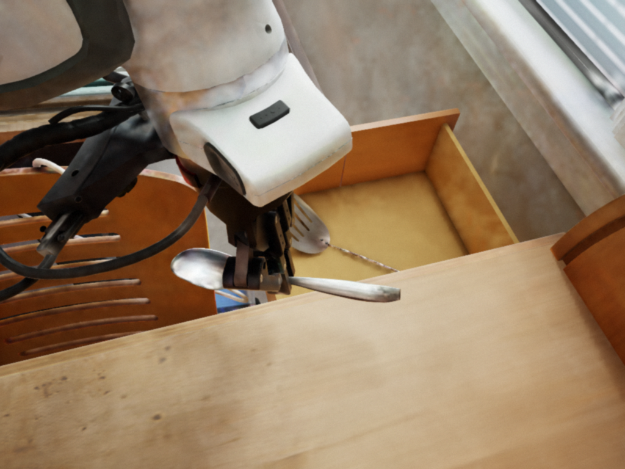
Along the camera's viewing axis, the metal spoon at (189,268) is 439 mm out.
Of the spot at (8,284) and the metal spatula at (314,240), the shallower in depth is the spot at (8,284).
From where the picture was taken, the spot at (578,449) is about 424 mm away.
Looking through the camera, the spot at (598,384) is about 457 mm away.
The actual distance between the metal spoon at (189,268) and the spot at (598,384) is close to 402 mm.
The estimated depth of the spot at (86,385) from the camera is 430 mm.
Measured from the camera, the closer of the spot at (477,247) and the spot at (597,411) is the spot at (597,411).
